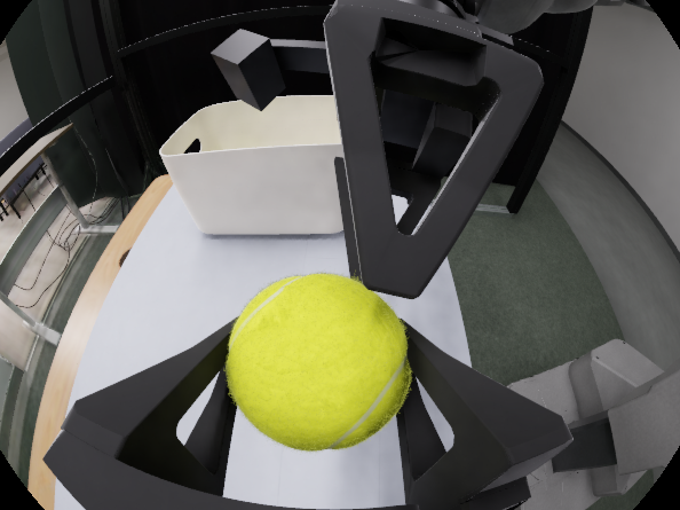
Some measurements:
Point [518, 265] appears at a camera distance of 1.154 m.
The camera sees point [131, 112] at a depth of 0.921 m.
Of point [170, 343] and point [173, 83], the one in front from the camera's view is point [170, 343].
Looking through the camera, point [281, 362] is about 0.064 m away.
